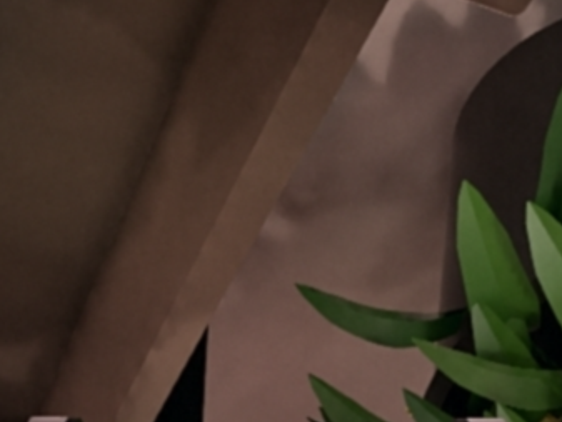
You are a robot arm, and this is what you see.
the spot at pixel 260,104 further than 10 centimeters from cam
(yes/no)

yes

the spot at pixel 202,322 further than 40 centimeters from cam
(yes/no)

no

the spot at pixel 219,169 further than 10 centimeters from cam
(yes/no)

yes

the spot at pixel 230,362 further than 100 centimeters from cam
(yes/no)

no

the spot at pixel 511,321 further than 100 centimeters from cam
(yes/no)

no

the spot at pixel 502,140 further than 30 centimeters from cam
(yes/no)

yes

Estimate depth: the spot at pixel 139,60. [cm]

32.8

What distance separates the spot at pixel 511,321 from the spot at pixel 202,322, in cm?

19.7

